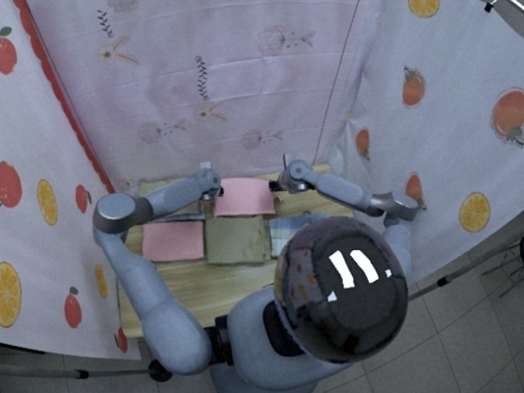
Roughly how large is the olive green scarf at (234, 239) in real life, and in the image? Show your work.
Actual span ≈ 25.6 cm
Opposite edges: (205, 240), (270, 239)
Span in pixels = √((270 - 205)² + (240 - 239)²) = 65 px
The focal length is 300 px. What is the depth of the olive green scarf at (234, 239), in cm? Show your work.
Depth = focal length × actual span / span in pixels = 300 × 25.6 / 65 = 118.2 cm
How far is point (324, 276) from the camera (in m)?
0.252
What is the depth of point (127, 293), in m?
0.547
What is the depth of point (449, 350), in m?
1.484
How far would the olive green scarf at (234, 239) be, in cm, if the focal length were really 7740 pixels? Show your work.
Depth = focal length × actual span / span in pixels = 7740 × 25.6 / 65 = 3048.4 cm
